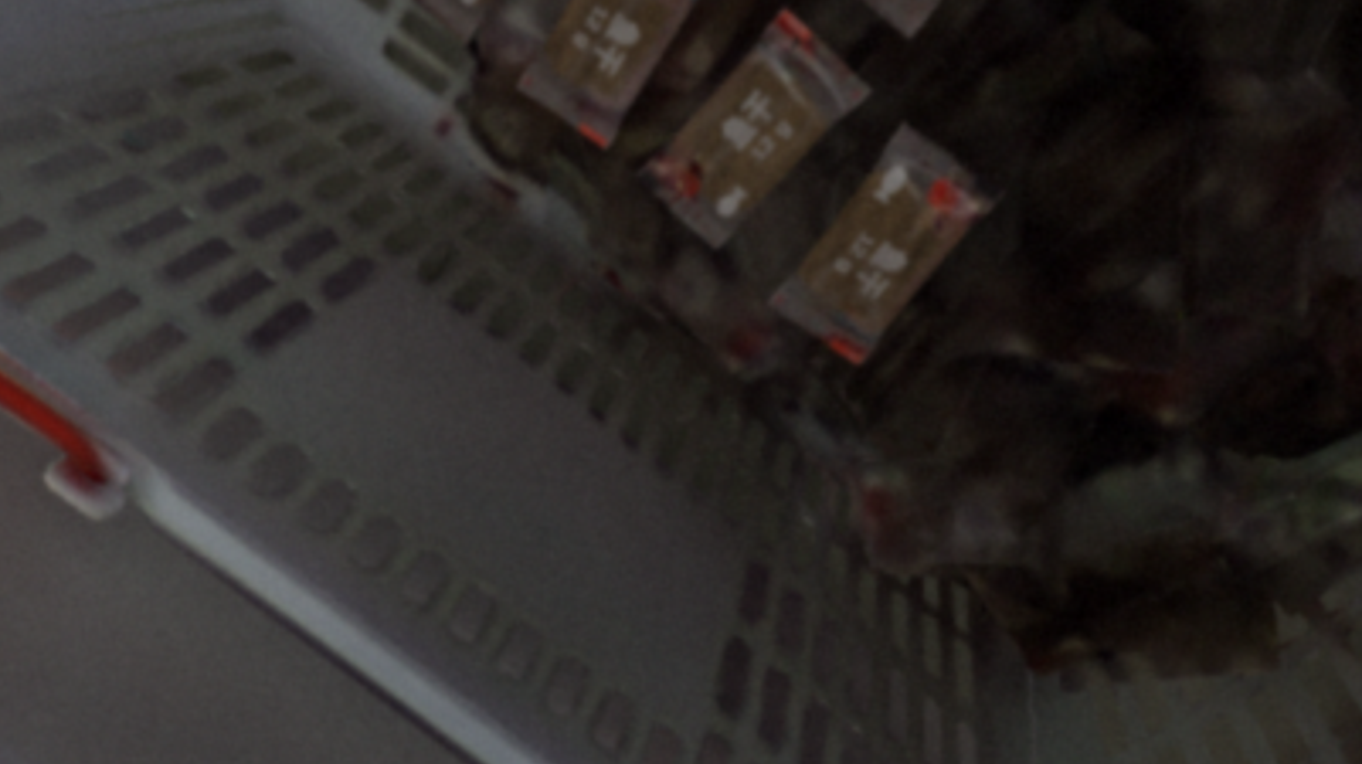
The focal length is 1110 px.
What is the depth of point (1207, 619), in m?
0.345
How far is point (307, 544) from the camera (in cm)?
28.0
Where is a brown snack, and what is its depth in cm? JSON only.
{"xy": [844, 266], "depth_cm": 36.5}
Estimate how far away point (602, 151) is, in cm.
40.7
